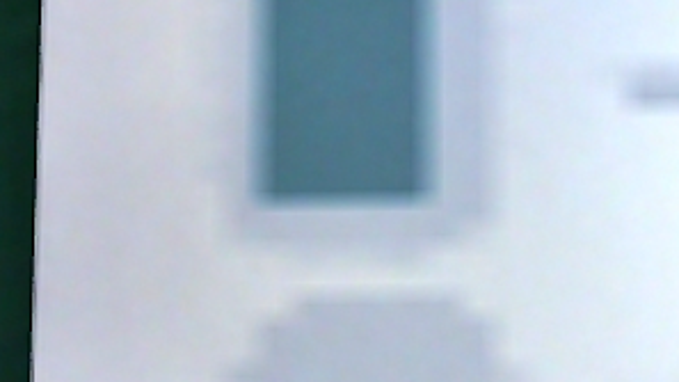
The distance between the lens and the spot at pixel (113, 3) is 0.10 metres.
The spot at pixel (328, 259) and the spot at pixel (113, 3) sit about 0.02 metres from each other.
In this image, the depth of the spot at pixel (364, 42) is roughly 0.10 metres.
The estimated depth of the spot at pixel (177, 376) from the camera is 0.10 metres.
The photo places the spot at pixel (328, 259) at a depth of 0.10 metres.
